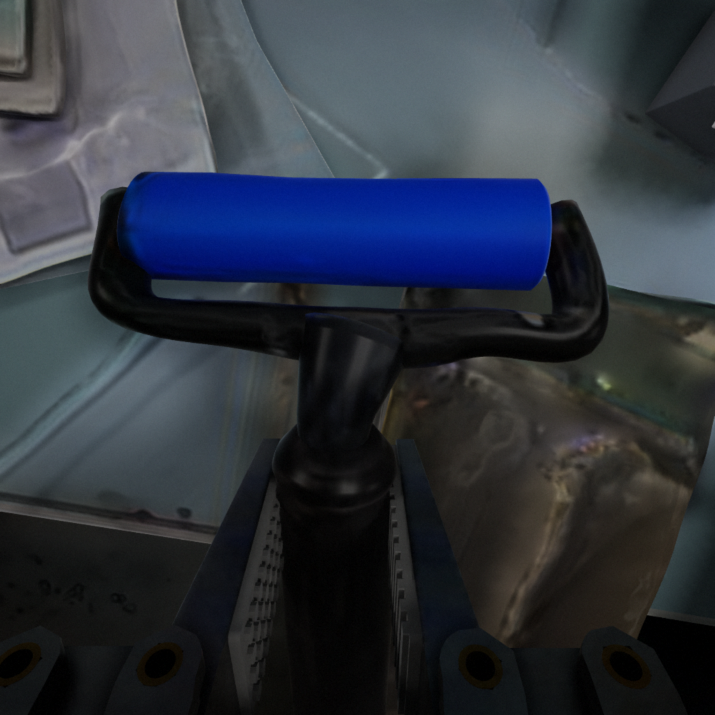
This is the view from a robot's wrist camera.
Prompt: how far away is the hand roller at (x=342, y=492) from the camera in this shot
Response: approx. 9.5 centimetres

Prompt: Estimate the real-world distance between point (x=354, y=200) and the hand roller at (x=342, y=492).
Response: approx. 6.5 centimetres

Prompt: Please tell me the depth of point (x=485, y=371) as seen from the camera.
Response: approx. 16.5 centimetres

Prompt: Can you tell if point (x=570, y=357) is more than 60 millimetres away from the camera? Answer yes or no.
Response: yes

